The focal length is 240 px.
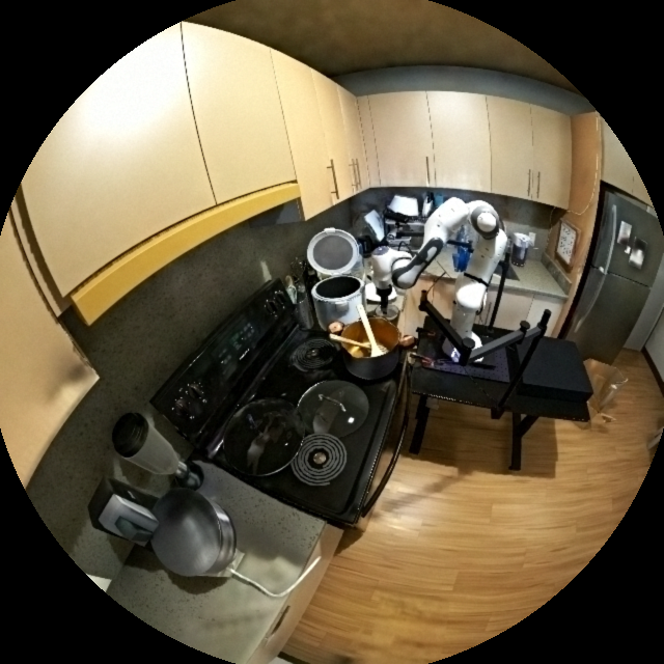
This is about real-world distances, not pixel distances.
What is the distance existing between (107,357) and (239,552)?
2.264 feet

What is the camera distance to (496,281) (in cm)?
138.3

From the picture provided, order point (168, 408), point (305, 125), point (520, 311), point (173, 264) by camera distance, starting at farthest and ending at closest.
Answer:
point (520, 311), point (305, 125), point (173, 264), point (168, 408)

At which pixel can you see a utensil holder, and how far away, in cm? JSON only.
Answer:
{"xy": [303, 307], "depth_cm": 119.2}

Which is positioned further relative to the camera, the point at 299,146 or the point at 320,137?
the point at 320,137

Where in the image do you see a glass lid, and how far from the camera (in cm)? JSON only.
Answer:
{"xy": [325, 409], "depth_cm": 80.4}

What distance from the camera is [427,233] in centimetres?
76.5

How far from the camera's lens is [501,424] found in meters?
1.40

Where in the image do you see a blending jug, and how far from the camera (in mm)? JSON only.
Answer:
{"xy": [147, 448], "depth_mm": 466}

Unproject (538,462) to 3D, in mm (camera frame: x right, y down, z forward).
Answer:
(1492, 939, 1066)

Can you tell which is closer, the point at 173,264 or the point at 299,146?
the point at 173,264

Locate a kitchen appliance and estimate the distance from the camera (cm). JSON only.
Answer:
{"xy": [196, 545], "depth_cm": 28.3}

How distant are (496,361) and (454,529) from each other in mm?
1046

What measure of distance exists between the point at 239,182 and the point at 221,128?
16.7 centimetres

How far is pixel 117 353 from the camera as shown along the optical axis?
499mm

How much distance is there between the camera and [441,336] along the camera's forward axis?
1.21 m

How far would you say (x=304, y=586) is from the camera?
561 millimetres

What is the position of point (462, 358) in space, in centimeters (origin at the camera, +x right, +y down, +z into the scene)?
(30.6, 6.2, 50.0)

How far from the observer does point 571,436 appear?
3.545 feet

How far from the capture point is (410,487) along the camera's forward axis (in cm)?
124.6

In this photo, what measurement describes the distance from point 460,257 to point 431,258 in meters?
1.20
